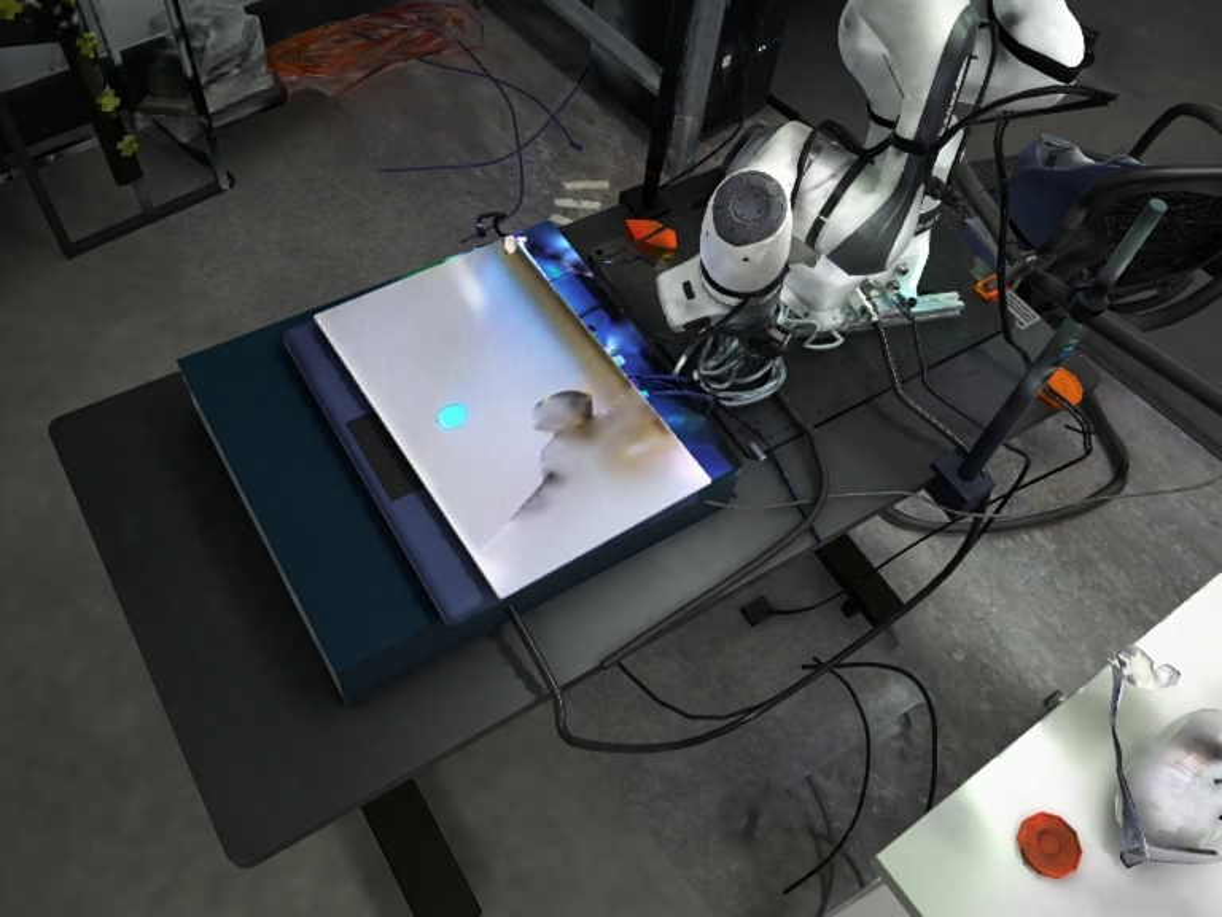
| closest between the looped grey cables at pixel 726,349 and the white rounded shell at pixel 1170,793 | white rounded shell |
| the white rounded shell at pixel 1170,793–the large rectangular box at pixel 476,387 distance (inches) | 31.3 |
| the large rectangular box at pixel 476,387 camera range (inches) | 43.6 |
